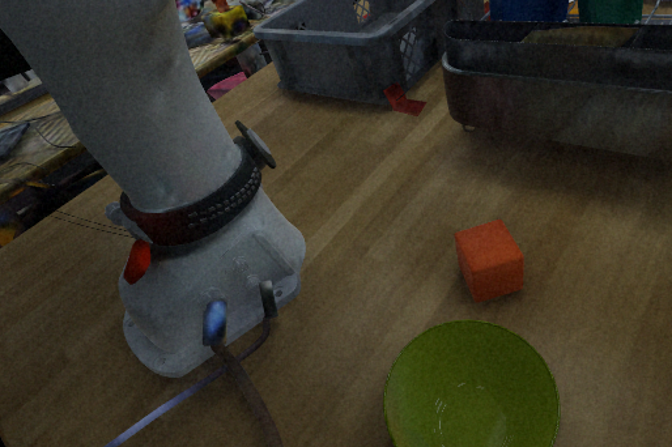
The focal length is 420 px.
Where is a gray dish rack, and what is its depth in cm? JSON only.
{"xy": [666, 119], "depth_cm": 37.9}
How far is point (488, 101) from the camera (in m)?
0.475
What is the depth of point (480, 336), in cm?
33.1
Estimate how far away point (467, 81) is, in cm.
47.3
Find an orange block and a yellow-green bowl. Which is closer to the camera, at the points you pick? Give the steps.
Orange block: at (485, 243), depth: about 38.6 cm
Yellow-green bowl: at (447, 401), depth: about 34.3 cm
Comparison: 34.3 < 38.6
Closer to the camera: yellow-green bowl
